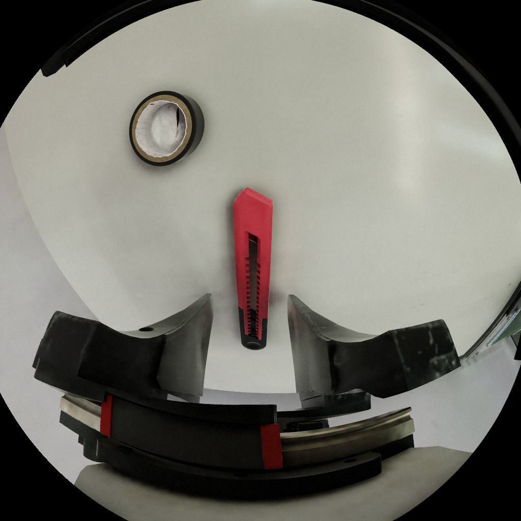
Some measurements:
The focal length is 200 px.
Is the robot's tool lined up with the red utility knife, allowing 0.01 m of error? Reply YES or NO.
NO
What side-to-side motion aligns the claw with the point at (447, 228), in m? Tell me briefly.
About 0.152 m right, I think.
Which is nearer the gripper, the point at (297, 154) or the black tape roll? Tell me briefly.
The point at (297, 154) is closer.
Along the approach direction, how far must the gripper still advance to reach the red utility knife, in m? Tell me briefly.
Still 0.010 m.
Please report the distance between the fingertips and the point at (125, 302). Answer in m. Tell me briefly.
The fingertips are 0.157 m from the point at (125, 302).
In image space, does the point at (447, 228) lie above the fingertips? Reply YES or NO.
YES.
